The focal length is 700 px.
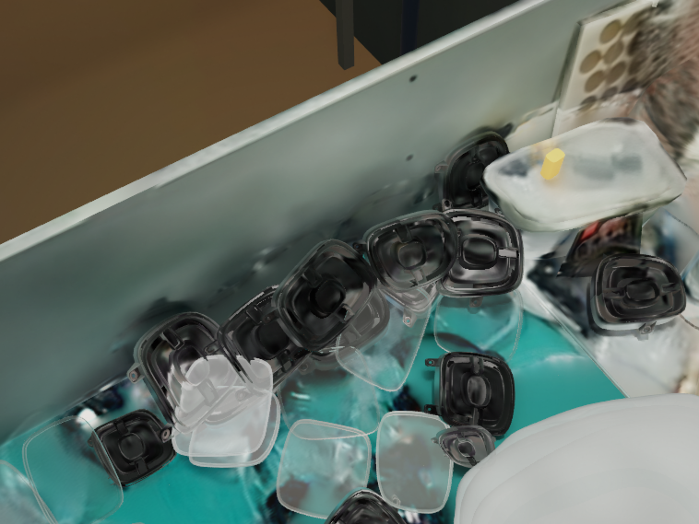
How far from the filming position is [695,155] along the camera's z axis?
102.3 centimetres

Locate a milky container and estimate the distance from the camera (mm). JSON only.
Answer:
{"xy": [543, 179], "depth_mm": 1012}

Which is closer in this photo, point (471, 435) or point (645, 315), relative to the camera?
point (471, 435)

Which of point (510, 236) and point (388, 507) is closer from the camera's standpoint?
point (388, 507)

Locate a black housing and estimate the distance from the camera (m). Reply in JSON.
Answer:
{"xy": [662, 295], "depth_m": 0.985}

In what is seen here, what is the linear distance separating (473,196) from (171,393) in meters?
0.522

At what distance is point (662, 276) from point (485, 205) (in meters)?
0.273

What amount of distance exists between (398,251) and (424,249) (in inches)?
1.45

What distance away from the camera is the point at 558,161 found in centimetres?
97.8

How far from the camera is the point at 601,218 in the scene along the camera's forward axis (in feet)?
3.210

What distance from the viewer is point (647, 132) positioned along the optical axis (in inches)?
40.14

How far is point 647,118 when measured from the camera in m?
1.079

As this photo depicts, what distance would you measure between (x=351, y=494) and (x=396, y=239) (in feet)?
1.111

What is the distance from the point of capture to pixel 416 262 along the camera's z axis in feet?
3.195

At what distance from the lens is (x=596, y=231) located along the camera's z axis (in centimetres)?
100.3

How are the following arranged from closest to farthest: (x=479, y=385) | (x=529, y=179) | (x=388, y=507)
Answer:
(x=388, y=507)
(x=479, y=385)
(x=529, y=179)

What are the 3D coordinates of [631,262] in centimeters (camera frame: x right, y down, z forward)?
(40.5, 0.1, 100.4)

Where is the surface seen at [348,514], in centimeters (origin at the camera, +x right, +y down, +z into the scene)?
(-0.2, 29.9, 82.8)

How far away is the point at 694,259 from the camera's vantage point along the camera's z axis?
96.6 centimetres
